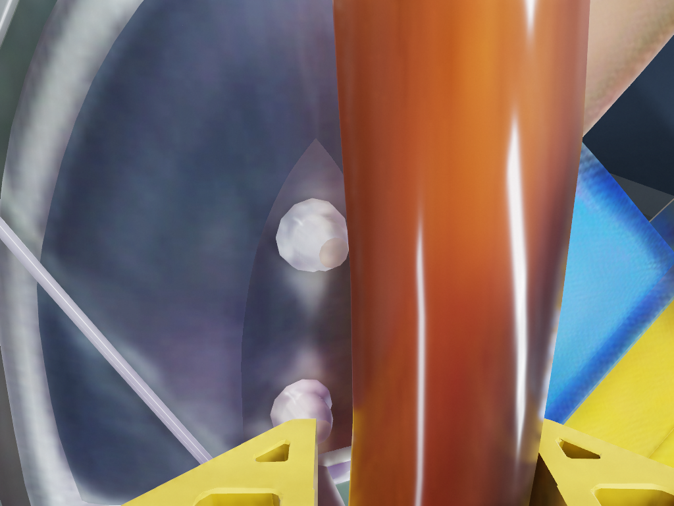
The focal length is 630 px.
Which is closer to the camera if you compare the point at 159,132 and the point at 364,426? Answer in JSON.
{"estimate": "point at 364,426"}

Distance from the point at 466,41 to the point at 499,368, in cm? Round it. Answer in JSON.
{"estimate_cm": 4}

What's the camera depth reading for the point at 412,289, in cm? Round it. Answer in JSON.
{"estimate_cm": 7}

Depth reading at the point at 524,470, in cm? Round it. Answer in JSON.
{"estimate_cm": 8}

